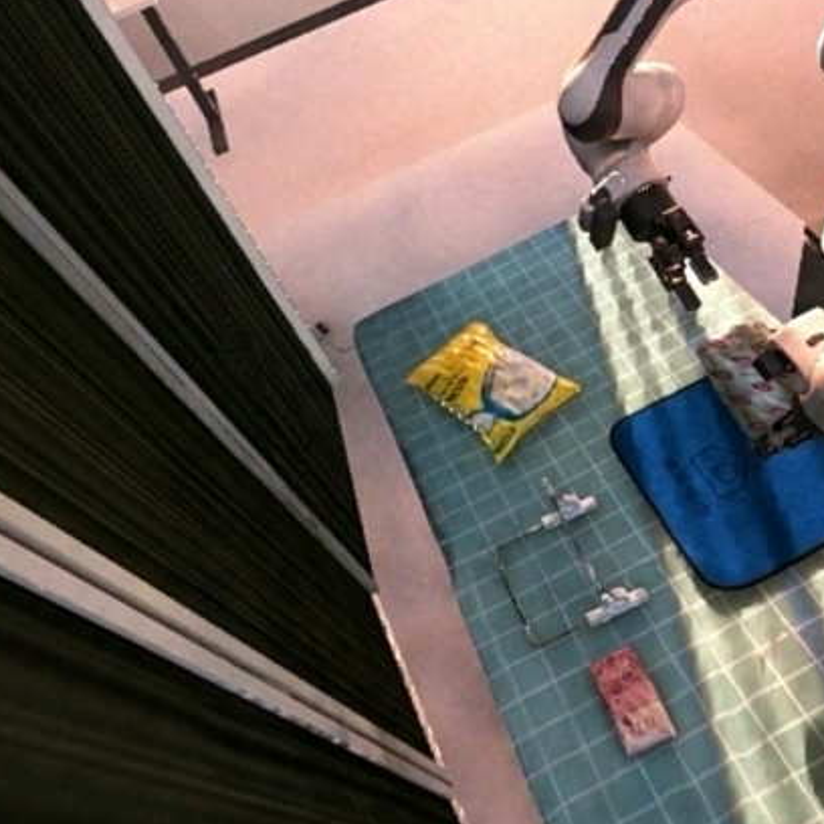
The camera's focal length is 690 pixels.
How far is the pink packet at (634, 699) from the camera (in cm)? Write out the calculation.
Real size: about 6.0 cm
Opposite edges: (608, 713), (654, 690)
Apparent size = sqrt((654 - 608)^2 + (713 - 690)^2) = 51 px
Distance from the camera = focal length * real size / apparent size = 690 * 6.0 / 51 = 81.2 cm
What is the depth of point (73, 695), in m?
0.472
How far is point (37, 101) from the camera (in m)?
0.943
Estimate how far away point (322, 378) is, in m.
2.056
